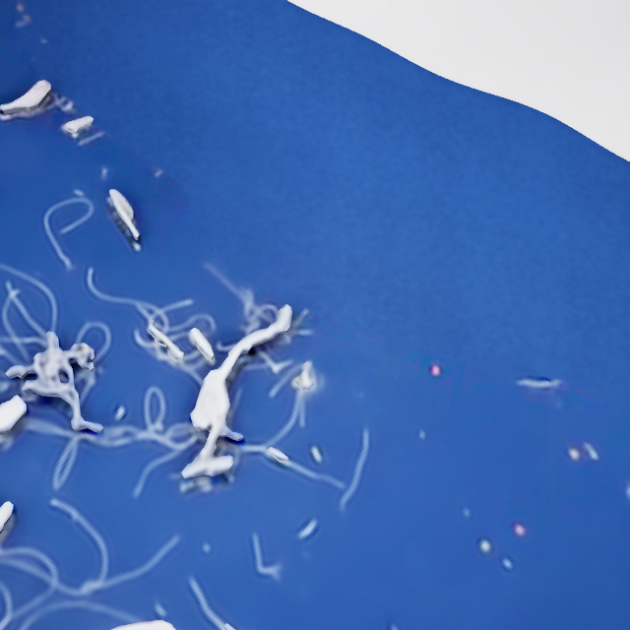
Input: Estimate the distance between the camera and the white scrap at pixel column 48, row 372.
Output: 66.2 cm
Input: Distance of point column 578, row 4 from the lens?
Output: 78.0 cm
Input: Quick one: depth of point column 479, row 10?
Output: 77.6 cm
